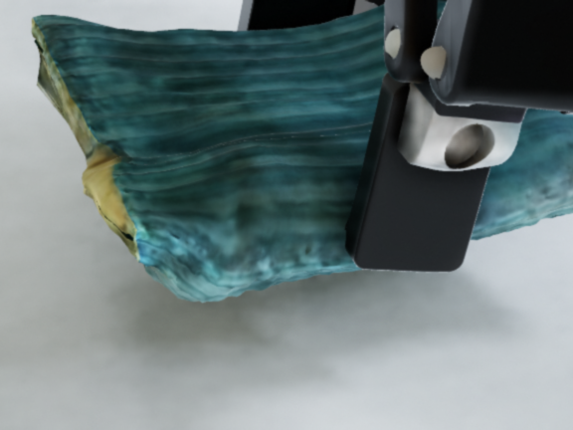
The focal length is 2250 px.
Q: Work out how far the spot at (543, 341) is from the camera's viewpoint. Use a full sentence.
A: From the viewpoint of this photo, the spot at (543, 341) is 17.0 in away.
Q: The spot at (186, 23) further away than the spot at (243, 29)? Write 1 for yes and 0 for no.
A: 1
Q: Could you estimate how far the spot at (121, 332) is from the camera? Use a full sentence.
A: The distance from the camera to the spot at (121, 332) is 17.3 in.
